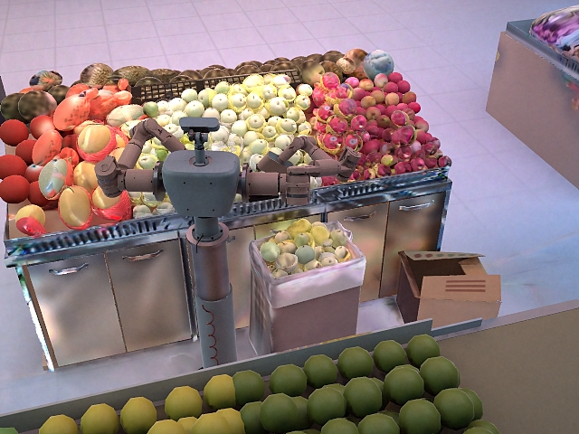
What's the distance between the grey metal display rail at pixel (117, 227) and the cabinet door at pixel (158, 276)? [metres] Answer in a sentence. -> A string stretched from the grey metal display rail at pixel (117, 227) to the cabinet door at pixel (158, 276) would measure 0.38 metres.
What is the Euclidean distance between the spot at pixel (95, 338) and the spot at pixel (267, 422)? [metres] Answer in a sentence. -> The straight-line distance between the spot at pixel (95, 338) and the spot at pixel (267, 422) is 1.74 metres.
How far into the scene is the cabinet door at pixel (158, 276), counting from the camera? [metres] Answer in a sentence. -> The cabinet door at pixel (158, 276) appears at a camera distance of 3.45 metres.
How far is the grey metal display rail at pixel (117, 227) from where the picture was taken? [metres] Answer in a sentence. -> The z-distance from the camera to the grey metal display rail at pixel (117, 227) is 3.22 metres.
Is it the spot at pixel (94, 212) or the spot at pixel (307, 108) that's closer to the camera? Answer in a sentence. -> Weighing the spot at pixel (94, 212) against the spot at pixel (307, 108) for camera distance, the nearer is the spot at pixel (94, 212).
Give me the range from the camera to the spot at pixel (95, 338). [metres] Answer in a sentence. -> The spot at pixel (95, 338) is at a depth of 3.57 metres.
If I'm looking through this camera, how far away is the spot at pixel (308, 410)? [metres] Answer in a sentence. -> The spot at pixel (308, 410) sits 2.19 metres from the camera.
Which is further off, the spot at pixel (267, 422) or the spot at pixel (455, 318)? Answer in a sentence. -> Of the spot at pixel (267, 422) and the spot at pixel (455, 318), the one with the larger depth is the spot at pixel (455, 318).
